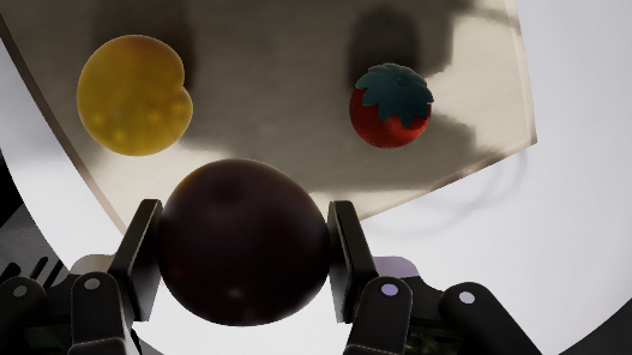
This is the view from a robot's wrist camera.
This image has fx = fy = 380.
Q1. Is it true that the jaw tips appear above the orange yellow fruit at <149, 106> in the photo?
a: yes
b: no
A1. b

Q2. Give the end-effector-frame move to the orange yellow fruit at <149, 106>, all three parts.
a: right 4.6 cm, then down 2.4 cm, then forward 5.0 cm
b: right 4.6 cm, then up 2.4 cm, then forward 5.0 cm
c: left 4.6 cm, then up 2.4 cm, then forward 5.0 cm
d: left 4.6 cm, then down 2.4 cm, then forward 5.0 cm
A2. c

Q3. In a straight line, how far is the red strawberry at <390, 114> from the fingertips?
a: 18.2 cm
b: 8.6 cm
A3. b

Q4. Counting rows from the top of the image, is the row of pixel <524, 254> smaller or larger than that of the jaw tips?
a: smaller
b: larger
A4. b

